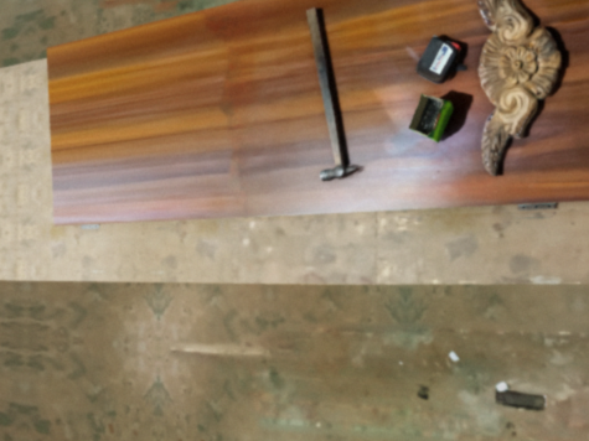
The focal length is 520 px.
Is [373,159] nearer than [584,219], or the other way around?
[584,219]

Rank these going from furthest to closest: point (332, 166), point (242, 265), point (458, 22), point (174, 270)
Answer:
point (174, 270) → point (242, 265) → point (332, 166) → point (458, 22)

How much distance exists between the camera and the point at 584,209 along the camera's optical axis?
0.950 metres

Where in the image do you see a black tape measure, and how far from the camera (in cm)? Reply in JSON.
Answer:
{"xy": [445, 57], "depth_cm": 103.1}

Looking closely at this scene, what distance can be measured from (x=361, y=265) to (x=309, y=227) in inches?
6.37

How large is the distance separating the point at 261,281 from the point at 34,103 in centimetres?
100.9

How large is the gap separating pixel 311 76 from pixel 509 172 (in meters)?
0.506

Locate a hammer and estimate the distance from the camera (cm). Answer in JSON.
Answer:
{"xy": [345, 170], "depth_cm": 115.5}

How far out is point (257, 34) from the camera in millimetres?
1296

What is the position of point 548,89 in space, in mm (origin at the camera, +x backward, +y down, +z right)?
(-939, -249, 483)

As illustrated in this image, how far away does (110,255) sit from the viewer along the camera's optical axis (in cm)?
158.7

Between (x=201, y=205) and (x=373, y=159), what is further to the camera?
(x=201, y=205)

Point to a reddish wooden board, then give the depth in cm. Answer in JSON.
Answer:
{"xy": [141, 94], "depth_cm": 149.0}

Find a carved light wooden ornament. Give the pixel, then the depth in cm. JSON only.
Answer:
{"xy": [526, 81], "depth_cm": 96.2}

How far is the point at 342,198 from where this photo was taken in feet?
3.906

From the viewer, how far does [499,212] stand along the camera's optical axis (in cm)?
103.3

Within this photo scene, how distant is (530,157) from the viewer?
3.216ft

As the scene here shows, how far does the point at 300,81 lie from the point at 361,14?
20.6 cm

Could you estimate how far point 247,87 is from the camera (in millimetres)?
1315

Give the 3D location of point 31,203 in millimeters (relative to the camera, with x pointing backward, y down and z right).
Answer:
(-1768, -54, -813)

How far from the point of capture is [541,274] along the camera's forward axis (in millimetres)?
988
